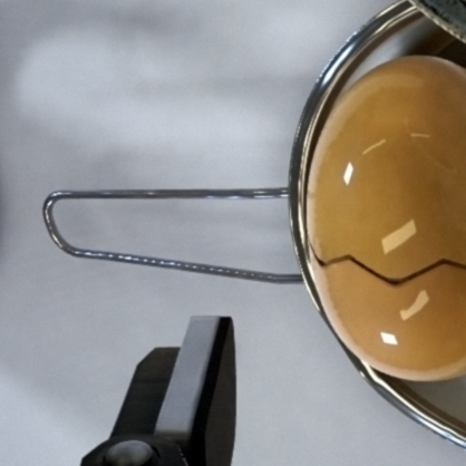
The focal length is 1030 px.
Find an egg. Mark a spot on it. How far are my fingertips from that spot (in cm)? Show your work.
Where the fingertips would meet: at (402, 355), depth ≈ 17.2 cm
Egg: at (405, 145), depth ≈ 17.6 cm
Forward = object depth - fingertip depth = 17.6 - 17.2 = 0.4 cm
Right of the fingertips ≈ 0.1 cm
Down from the fingertips ≈ -3.5 cm
Distance = √(forward² + right² + down²) = √(0.4² + 0.1² + (-3.5)²) = 3.5 cm
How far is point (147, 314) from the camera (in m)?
0.28
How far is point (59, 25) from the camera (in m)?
0.26
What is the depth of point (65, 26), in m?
0.26
